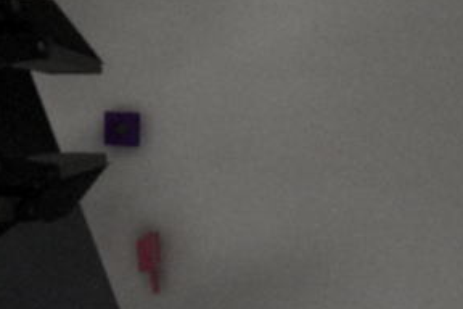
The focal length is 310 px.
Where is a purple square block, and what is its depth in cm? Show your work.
Location: (132, 135)
Edge pixels: (104, 128), (139, 128)
Apparent size = 139 - 104 = 35 px
Actual size ~ 2.3 cm
Distance = focal length * actual size / apparent size = 310 * 2.3 / 35 = 20.4 cm
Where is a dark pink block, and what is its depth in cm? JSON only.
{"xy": [147, 245], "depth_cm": 19.2}
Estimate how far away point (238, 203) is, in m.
0.21
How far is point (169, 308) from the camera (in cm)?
21.2
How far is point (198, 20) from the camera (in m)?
0.20
